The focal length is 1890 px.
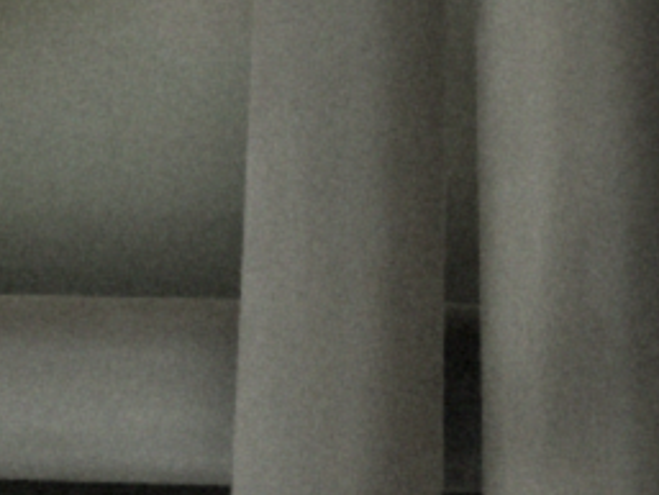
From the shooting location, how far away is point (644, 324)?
25.9 centimetres

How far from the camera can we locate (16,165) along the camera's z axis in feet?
1.088

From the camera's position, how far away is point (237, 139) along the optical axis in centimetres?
33.1

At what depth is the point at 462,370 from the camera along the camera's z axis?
0.287 meters

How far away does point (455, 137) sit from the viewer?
1.083 ft

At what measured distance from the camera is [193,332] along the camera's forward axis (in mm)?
291

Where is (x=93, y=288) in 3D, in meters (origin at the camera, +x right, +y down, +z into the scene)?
(-0.041, 0.007, 0.324)

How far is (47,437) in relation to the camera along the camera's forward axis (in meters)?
0.290

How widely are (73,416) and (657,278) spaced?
0.299ft

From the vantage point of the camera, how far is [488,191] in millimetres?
273

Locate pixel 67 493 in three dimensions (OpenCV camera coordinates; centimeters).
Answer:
(-4.3, 4.1, 31.3)

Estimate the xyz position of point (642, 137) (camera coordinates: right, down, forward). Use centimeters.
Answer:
(4.4, -1.6, 26.8)

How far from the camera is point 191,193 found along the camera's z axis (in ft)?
1.078
